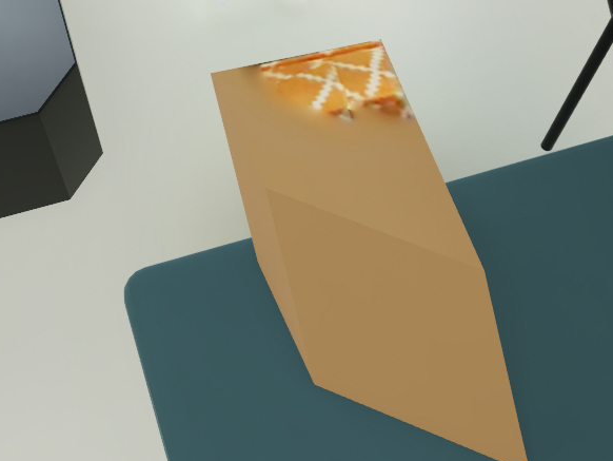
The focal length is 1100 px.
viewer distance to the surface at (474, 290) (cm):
100.0
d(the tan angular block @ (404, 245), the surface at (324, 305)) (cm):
9.8
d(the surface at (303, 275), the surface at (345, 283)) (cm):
4.1
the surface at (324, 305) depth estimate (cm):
104.2
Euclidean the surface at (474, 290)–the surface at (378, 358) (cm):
11.3
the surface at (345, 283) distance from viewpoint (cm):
103.2
